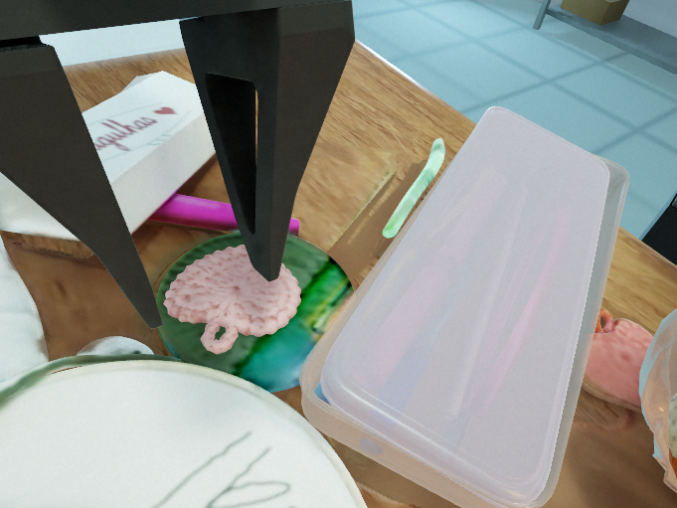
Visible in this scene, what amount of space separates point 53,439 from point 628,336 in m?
0.217

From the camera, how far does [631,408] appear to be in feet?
0.591

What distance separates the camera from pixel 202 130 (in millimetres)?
246

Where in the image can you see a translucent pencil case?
(495, 277)

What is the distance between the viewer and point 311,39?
100mm

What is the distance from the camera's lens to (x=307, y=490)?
0.455 ft

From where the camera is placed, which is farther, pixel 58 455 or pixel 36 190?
pixel 58 455

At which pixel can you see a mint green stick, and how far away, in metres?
[411,200], 0.221 metres

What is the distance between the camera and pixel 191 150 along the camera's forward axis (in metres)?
0.238

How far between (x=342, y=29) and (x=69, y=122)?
5.6 centimetres

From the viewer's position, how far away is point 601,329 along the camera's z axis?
202mm

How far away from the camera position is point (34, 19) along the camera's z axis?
0.248 feet

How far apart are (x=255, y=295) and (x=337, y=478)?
0.078 meters

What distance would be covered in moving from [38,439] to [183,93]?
7.04 inches

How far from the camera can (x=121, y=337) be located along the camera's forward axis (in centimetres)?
18.0

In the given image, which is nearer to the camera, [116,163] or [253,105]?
[253,105]

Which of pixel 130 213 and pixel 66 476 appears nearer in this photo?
pixel 66 476

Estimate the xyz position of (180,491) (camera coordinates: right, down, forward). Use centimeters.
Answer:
(-4.4, 6.7, 13.5)

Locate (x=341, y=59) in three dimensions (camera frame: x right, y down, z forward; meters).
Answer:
(0.001, -0.043, 0.108)
